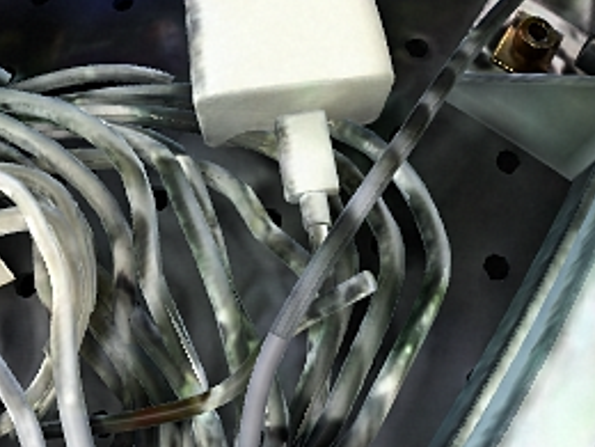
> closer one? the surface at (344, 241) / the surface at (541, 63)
The surface at (344, 241).
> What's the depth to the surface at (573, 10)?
0.132 m.
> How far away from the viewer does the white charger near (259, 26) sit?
0.117 m.
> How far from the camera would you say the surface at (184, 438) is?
0.108 m.
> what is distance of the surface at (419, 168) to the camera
0.132 m.
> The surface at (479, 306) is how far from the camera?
0.123 m.
